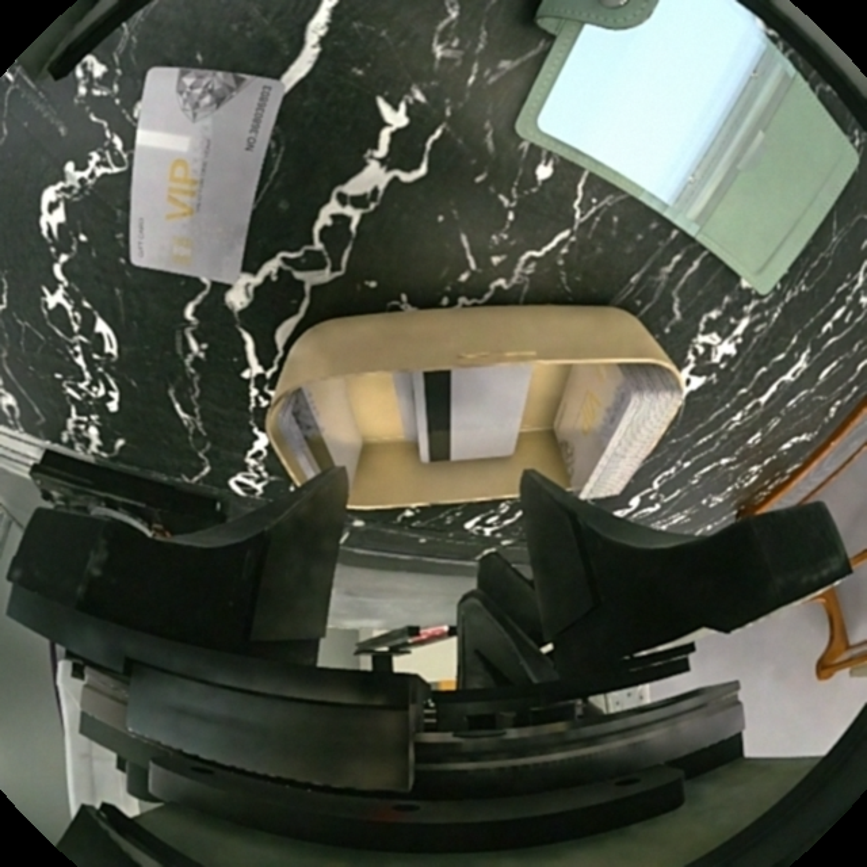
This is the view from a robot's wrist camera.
Query: Along the gripper's pointing direction, how far is the fingertip plane from the beige open box located at (400, 463)? Use cm.
Result: 4.6 cm
Query: Figure out whether the green card holder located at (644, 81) lies left or right of the hand.
Result: right
Query: remaining TCP advance to the green card holder? Use cm.
Result: 3.8 cm
